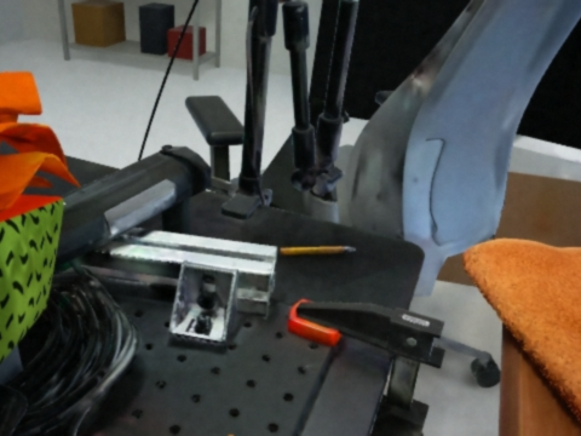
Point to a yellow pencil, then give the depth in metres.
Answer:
[305,252], 0.489 metres

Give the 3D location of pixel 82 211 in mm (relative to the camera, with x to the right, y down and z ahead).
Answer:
(-145, -5, 368)

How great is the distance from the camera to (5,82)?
0.930 feet

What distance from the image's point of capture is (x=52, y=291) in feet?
1.134

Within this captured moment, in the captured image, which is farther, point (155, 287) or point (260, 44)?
point (260, 44)

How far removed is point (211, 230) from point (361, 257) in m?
0.146

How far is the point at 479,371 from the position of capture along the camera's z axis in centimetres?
134.9

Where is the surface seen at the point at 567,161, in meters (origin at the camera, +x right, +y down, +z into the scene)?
(0.826, -0.168, 1.630)

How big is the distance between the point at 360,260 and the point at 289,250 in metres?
0.065

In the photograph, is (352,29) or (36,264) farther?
(352,29)

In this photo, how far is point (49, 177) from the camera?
1.933 ft

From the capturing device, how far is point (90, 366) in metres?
0.309

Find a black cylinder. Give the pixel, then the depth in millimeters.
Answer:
(91,213), 371 millimeters

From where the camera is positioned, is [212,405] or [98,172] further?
[98,172]

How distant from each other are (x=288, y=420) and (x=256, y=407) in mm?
21

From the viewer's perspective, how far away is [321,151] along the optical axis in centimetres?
59.5

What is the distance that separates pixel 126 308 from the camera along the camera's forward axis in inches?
15.40

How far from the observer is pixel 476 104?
2.736 feet

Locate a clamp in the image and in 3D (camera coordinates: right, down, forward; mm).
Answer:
(413, 350), at (80, 87, 353)

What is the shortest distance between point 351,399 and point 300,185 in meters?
0.304
